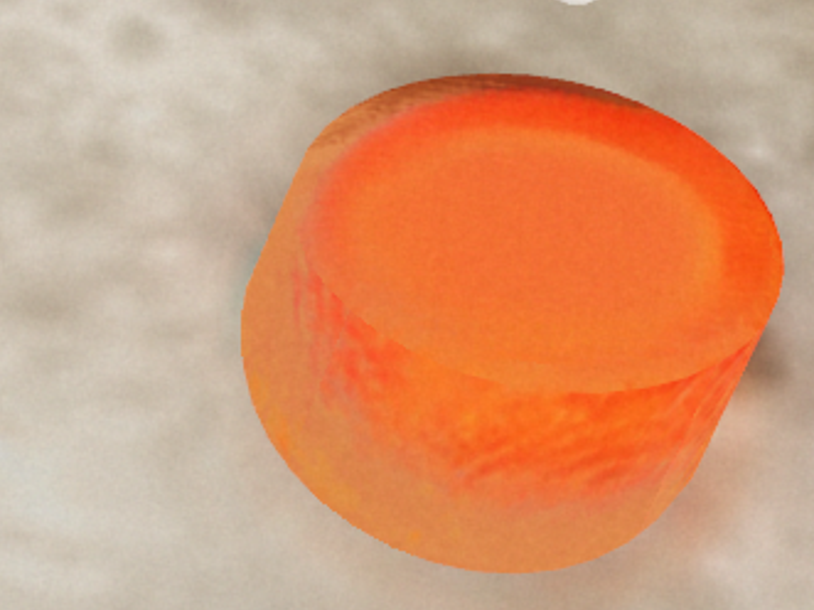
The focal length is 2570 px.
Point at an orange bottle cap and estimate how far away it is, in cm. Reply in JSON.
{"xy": [436, 352], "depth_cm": 18.0}
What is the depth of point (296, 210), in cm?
19.2
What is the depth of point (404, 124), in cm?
20.0
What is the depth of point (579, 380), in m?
0.18
